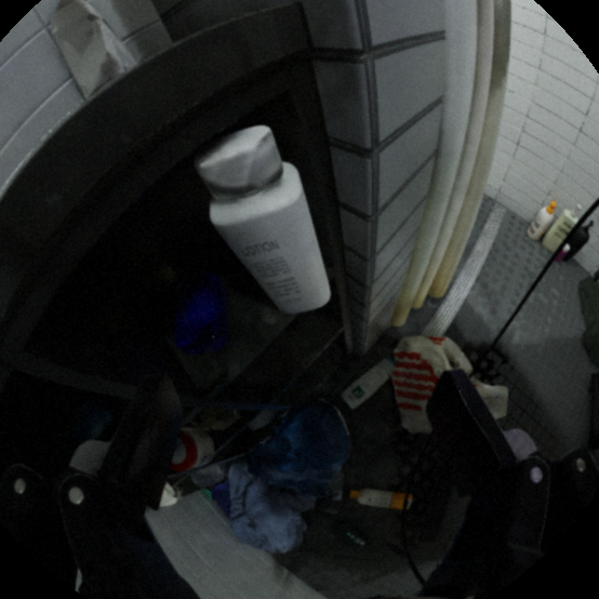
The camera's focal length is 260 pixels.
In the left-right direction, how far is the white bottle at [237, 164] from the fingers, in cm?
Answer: left by 3.5 cm
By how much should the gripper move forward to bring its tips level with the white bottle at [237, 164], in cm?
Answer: 8.8 cm
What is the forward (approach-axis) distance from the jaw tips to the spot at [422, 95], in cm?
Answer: 15.3 cm
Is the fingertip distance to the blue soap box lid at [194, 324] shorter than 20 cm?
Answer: nope
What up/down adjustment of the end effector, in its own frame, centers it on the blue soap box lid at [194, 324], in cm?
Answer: down by 11.8 cm
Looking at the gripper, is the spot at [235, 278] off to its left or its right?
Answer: left
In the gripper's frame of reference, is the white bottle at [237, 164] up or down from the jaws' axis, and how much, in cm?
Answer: up by 6.6 cm
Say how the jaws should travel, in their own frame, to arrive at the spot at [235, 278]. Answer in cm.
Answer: left by 8.2 cm / down by 9.0 cm / forward by 26.9 cm
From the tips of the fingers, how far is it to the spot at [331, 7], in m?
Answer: 0.180 m
